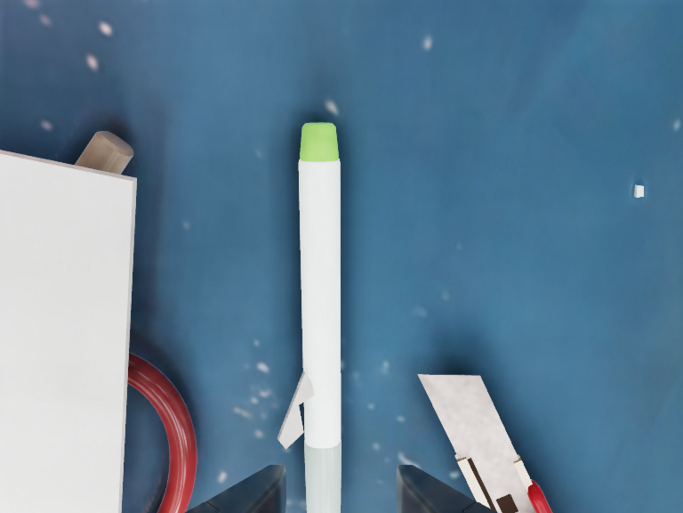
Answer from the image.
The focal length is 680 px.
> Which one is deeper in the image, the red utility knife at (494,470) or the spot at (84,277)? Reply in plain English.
Between the spot at (84,277) and the red utility knife at (494,470), the object deeper in the scene is the red utility knife at (494,470).
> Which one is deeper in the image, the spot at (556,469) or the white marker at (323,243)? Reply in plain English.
Between the white marker at (323,243) and the spot at (556,469), the object deeper in the scene is the spot at (556,469).
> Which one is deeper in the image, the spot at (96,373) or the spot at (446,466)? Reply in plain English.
Between the spot at (446,466) and the spot at (96,373), the object deeper in the scene is the spot at (446,466).
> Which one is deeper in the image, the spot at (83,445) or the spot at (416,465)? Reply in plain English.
Between the spot at (416,465) and the spot at (83,445), the object deeper in the scene is the spot at (416,465).
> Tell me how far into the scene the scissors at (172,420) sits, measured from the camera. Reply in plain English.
The z-distance from the camera to the scissors at (172,420) is 20.4 centimeters.
